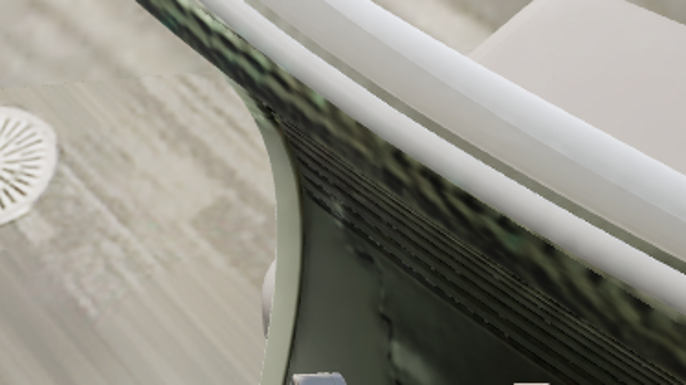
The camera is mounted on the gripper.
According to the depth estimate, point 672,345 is 28.1cm from the camera.
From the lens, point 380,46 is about 34.1cm away.
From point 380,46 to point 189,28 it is 6.0cm.
